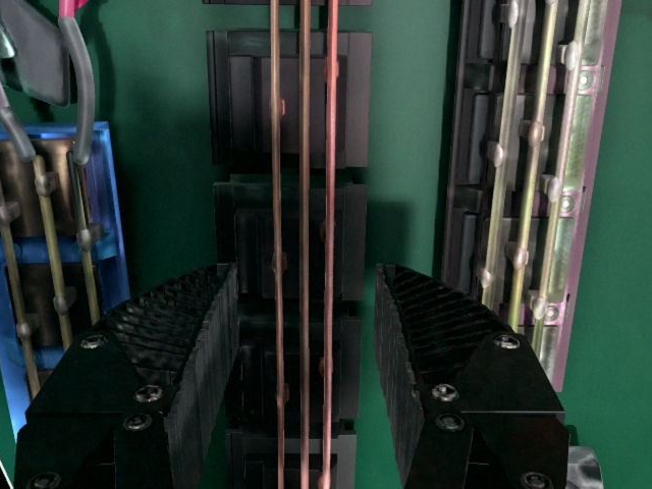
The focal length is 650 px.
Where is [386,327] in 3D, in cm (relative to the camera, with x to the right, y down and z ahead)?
(1.4, 2.0, 15.5)

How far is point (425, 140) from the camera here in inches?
9.41

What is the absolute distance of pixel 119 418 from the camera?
107 mm

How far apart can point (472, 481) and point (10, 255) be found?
0.566 ft

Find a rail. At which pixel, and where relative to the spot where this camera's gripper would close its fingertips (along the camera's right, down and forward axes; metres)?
(280, 85), offset (-0.009, -0.068, 0.026)

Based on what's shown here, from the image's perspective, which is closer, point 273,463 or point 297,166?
point 297,166

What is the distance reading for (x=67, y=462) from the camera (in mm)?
98

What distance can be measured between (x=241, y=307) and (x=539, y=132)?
129 millimetres

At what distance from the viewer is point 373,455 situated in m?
0.29

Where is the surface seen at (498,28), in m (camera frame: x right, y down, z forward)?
(0.054, -0.068, 0.203)

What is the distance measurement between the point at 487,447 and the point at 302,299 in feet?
0.41

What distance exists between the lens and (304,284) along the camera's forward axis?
219 mm

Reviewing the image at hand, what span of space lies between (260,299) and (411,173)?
0.07 meters

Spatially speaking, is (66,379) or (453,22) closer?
(66,379)

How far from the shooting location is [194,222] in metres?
0.25

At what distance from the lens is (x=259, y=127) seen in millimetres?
211

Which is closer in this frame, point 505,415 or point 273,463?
point 505,415

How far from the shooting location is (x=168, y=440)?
0.348 ft
